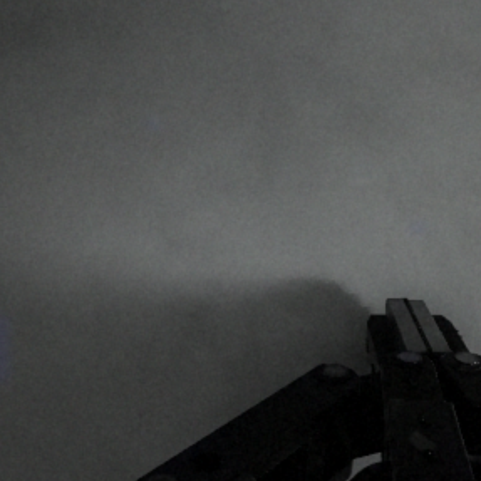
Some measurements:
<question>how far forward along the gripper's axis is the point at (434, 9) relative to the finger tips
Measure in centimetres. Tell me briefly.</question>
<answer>The point at (434, 9): 19 cm.</answer>
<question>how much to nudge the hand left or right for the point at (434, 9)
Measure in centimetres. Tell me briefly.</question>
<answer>For the point at (434, 9): 4 cm to the right.</answer>
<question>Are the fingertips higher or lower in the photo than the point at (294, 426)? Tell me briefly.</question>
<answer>In the photo, the fingertips appear higher than the point at (294, 426).</answer>
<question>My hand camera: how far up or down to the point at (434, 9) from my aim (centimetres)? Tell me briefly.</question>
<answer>A correction of 11 cm up.</answer>
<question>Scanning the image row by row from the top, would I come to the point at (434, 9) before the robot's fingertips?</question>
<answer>Yes.</answer>
